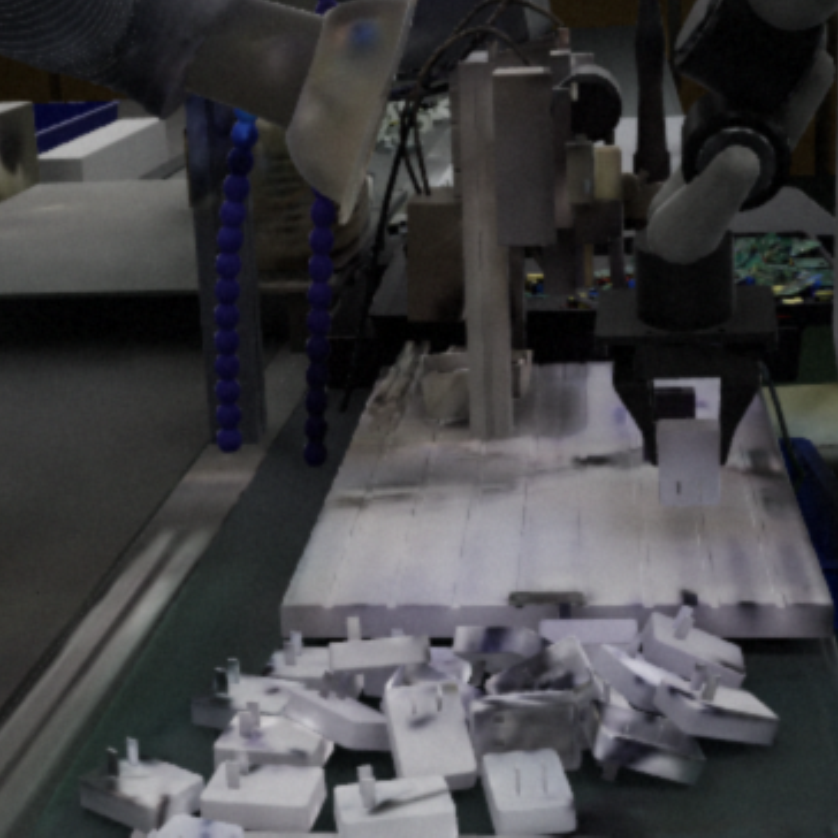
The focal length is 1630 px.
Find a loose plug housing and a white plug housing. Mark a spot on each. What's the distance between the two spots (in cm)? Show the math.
Loose plug housing: pixel (436, 726), depth ≈ 80.2 cm
White plug housing: pixel (701, 452), depth ≈ 98.0 cm
Gap in the image plane ≈ 20.8 cm
Depth gap = 98.0 − 80.2 = 17.8 cm
Distance = √(gap in the image plane² + depth gap²) = √(20.8² + 17.8²) = 27.4 cm
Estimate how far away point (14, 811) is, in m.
0.793
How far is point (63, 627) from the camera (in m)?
1.016
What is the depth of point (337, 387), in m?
1.477
